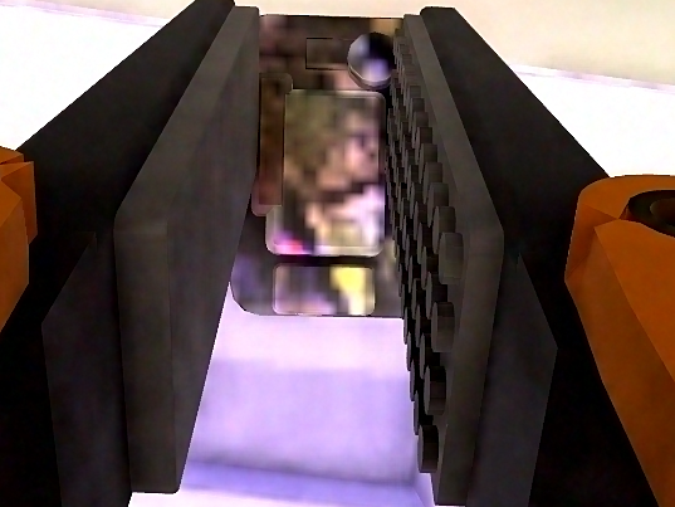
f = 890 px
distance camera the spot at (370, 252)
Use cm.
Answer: 11.2cm
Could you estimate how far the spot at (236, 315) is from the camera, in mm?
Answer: 151mm
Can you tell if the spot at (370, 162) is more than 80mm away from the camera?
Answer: Yes
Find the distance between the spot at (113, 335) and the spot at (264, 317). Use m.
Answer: 0.100m
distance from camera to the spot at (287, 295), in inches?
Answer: 4.4in
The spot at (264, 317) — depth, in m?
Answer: 0.151m
